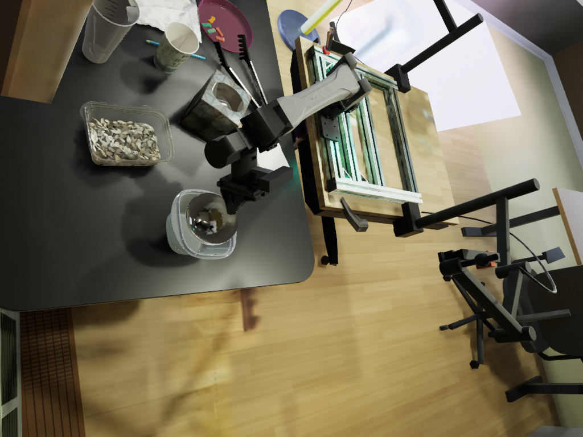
- how far away is the shiny silver container at (208, 206) from the camera in this shot
Measure in inches.
- It's roughly 39.4 inches from the lens.
- Let me know whether the paper cup at (175, 54) is farther from the camera than 72 inches.
- No
- Between point (113, 173) and point (116, 328), which is further from where the shot was taken?
- Point (116, 328) is the more distant one.
